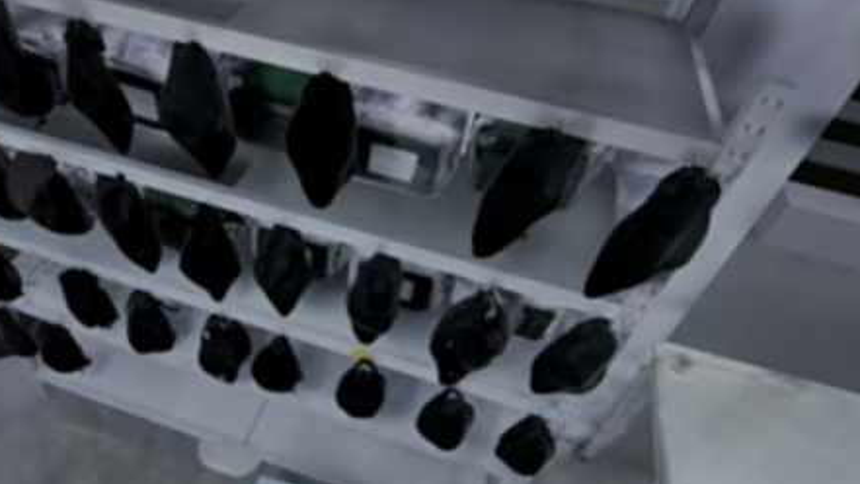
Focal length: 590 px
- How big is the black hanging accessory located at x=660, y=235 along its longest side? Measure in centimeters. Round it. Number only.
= 32
